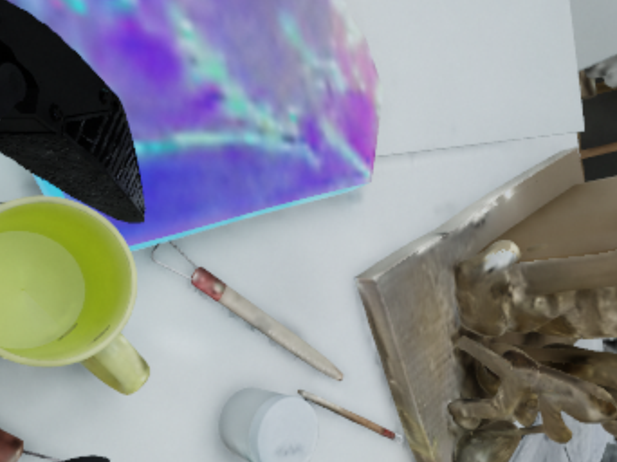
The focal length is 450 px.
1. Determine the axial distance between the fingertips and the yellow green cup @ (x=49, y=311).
2.8 inches
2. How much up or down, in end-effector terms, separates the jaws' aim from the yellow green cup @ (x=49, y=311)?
Up by 0.8 inches
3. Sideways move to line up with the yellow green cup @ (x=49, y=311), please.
Left by 3.8 inches
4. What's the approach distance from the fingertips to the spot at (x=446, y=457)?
14.3 inches
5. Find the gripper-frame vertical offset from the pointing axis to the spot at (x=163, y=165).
Up by 4.8 inches
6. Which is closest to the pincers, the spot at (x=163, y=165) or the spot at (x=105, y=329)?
The spot at (x=105, y=329)
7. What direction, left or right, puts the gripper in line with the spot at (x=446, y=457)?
Right
